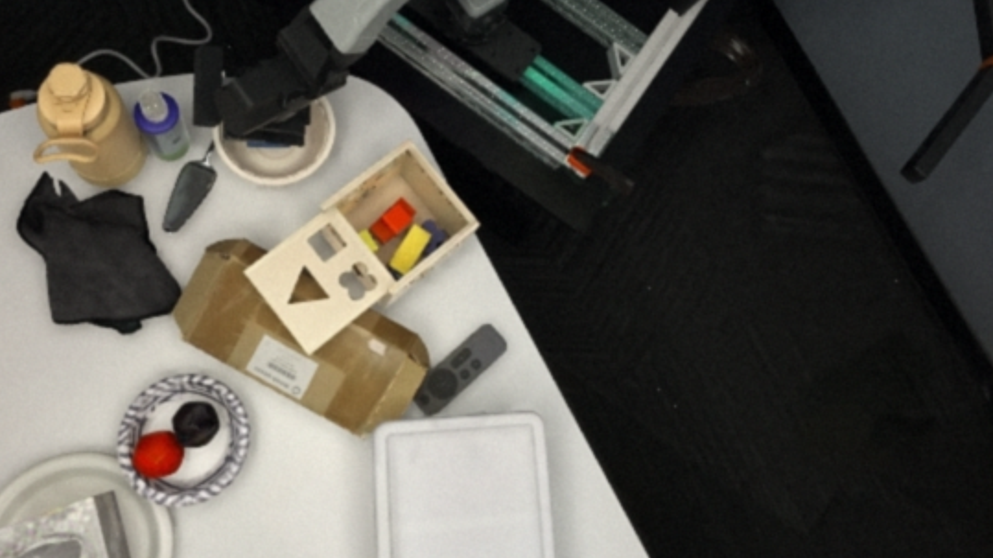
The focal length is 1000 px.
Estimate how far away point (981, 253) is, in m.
2.075
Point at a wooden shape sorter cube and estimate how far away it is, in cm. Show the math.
Position in the image: (279, 279)
Endpoints: (278, 317), (445, 181)
Apparent size = sqrt((445 - 278)**2 + (317 - 181)**2) = 215 px
True size ~ 25.6 cm
Distance = focal length * true size / apparent size = 1000 * 25.6 / 215 = 119.1 cm
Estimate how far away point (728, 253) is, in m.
2.232
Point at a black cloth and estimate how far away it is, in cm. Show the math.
Position in the image: (111, 240)
Endpoints: (67, 186), (128, 333)
Apparent size = sqrt((128 - 67)**2 + (333 - 186)**2) = 159 px
True size ~ 20.8 cm
Distance = focal length * true size / apparent size = 1000 * 20.8 / 159 = 130.8 cm
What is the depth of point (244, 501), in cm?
122.2
